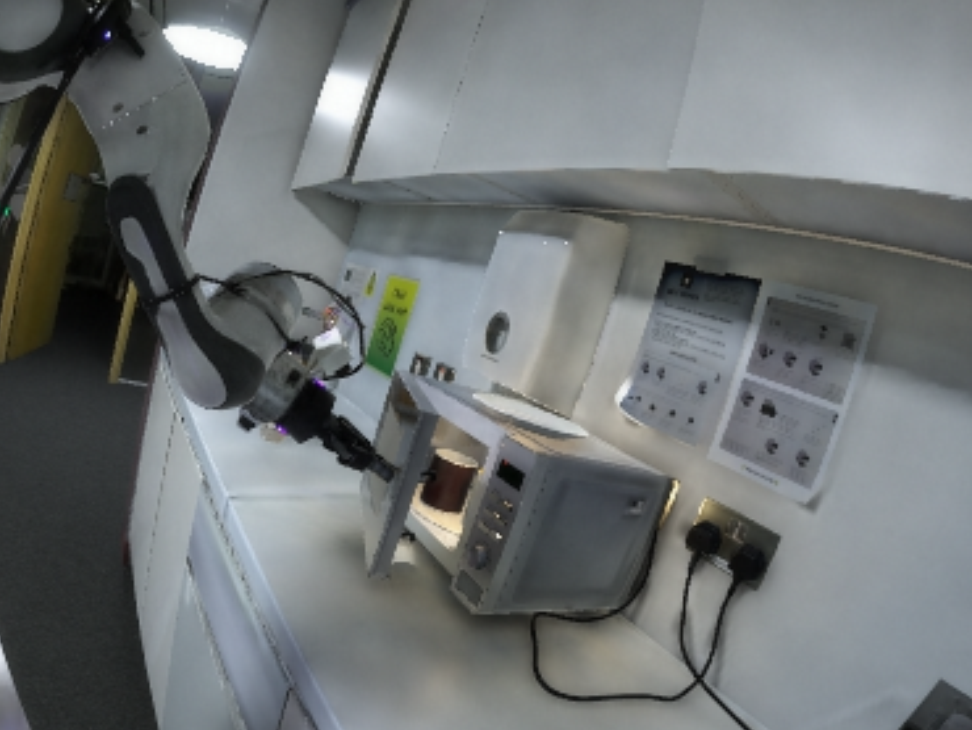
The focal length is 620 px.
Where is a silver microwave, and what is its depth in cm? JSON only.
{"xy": [587, 542], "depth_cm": 83.8}
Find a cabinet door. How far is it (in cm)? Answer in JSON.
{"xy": [200, 705], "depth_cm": 97.7}
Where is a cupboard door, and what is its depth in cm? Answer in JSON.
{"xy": [182, 481], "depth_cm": 133.3}
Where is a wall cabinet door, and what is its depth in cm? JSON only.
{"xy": [440, 9], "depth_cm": 125.4}
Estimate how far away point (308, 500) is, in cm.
106.8
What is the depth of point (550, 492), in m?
0.78
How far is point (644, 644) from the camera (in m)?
0.87
